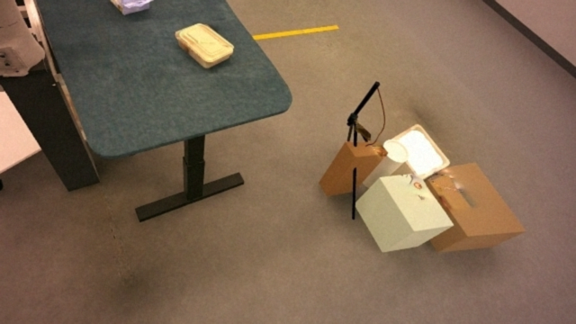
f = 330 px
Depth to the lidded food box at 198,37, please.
I'd estimate 1.22 meters.
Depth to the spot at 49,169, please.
I'd estimate 1.62 meters.
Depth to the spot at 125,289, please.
I'd estimate 1.42 meters.
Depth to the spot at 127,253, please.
I'd estimate 1.50 meters.
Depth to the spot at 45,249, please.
I'd estimate 1.43 meters.
